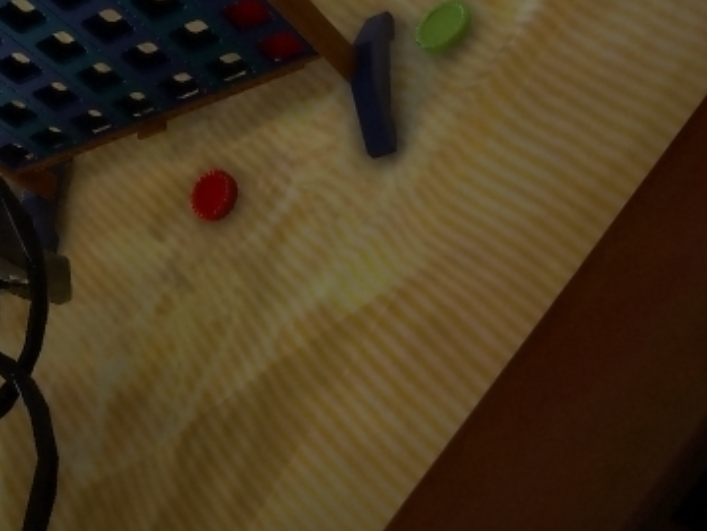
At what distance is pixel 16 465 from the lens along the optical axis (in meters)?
0.56

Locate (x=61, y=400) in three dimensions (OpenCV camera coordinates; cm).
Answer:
(-17.0, 7.9, 59.0)

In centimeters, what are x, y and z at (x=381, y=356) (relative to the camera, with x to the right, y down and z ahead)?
(1.3, 4.4, 50.8)

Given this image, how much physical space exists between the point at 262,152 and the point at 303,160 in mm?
32

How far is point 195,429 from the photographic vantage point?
0.54 metres

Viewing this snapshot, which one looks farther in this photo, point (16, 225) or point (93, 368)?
point (93, 368)

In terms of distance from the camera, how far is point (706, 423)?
1.115 feet

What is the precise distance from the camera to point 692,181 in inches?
14.39

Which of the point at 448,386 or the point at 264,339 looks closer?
the point at 448,386

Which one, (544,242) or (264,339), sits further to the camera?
(264,339)

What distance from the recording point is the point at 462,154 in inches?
20.47

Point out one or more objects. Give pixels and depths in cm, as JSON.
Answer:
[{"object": "red disc", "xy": [213, 203], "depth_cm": 61.5}, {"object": "green disc", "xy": [448, 18], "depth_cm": 56.4}]

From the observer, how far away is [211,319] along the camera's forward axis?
0.58 m

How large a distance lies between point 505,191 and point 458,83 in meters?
0.08

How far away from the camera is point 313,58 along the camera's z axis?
21.97 inches

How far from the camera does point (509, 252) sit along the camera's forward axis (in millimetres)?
489

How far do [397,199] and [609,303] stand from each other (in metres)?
0.19

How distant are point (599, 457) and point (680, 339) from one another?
0.154 feet
